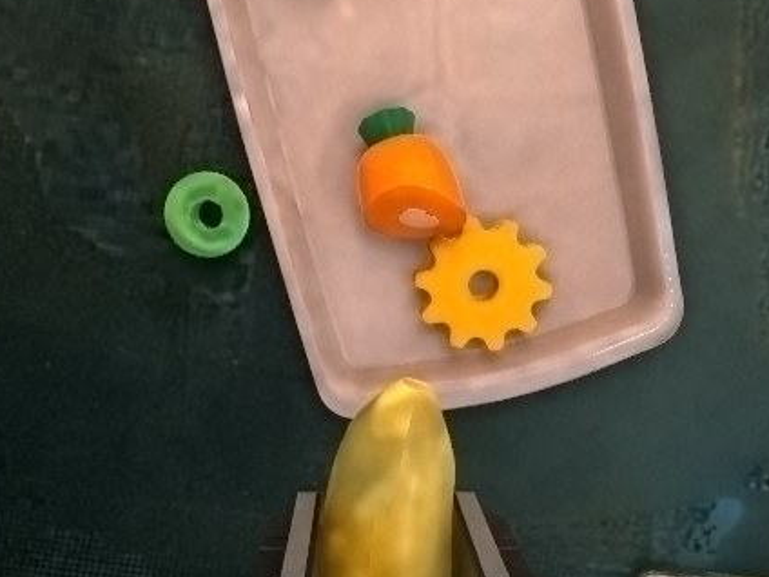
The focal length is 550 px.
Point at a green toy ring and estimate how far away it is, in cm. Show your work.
Location: (189, 196)
Edges: (165, 215), (250, 215)
Apparent size = 250 − 165 = 85 px
Real size ≈ 3.3 cm
Depth = focal length × real size / apparent size = 550 × 3.3 / 85 = 21.4 cm
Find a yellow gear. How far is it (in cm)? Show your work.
Location: (505, 300)
Edges: (421, 317), (543, 250)
Apparent size = √((543 − 421)² + (317 − 250)²) = 139 px
Real size ≈ 5.4 cm
Depth = focal length × real size / apparent size = 550 × 5.4 / 139 = 21.4 cm
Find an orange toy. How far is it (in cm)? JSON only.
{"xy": [410, 169], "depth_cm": 18.4}
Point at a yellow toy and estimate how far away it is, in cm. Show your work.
Location: (405, 559)
Edges: (321, 553), (451, 556)
Apparent size = √((451 − 321)² + (556 − 553)²) = 130 px
Real size ≈ 3.3 cm
Depth = focal length × real size / apparent size = 550 × 3.3 / 130 = 14.0 cm
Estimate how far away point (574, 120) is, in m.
0.218
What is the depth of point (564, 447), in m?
0.239
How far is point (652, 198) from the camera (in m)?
0.212
